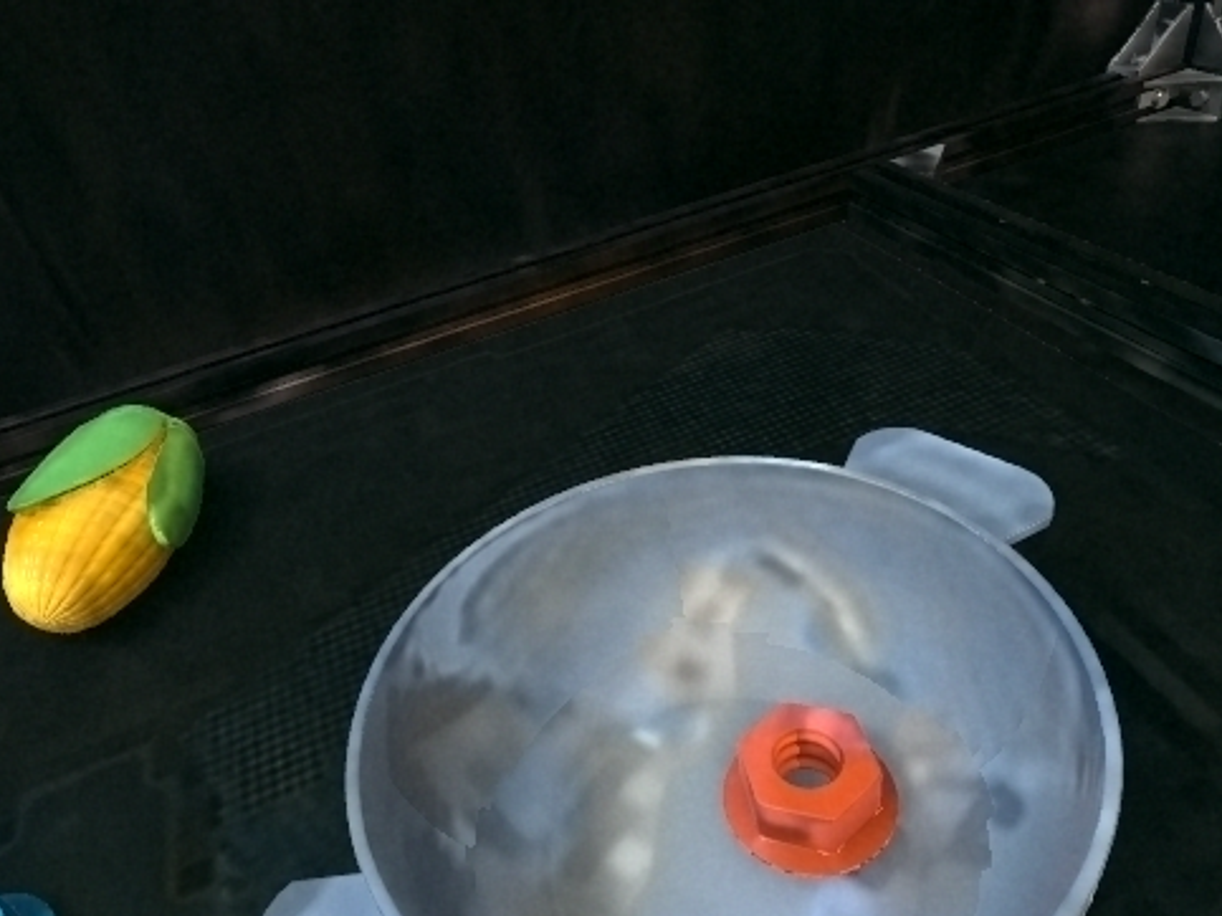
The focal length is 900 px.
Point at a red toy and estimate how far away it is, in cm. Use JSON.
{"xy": [795, 823], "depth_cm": 16.1}
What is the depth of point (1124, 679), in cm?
18.9
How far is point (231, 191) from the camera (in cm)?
31.7
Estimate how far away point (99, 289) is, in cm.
32.0
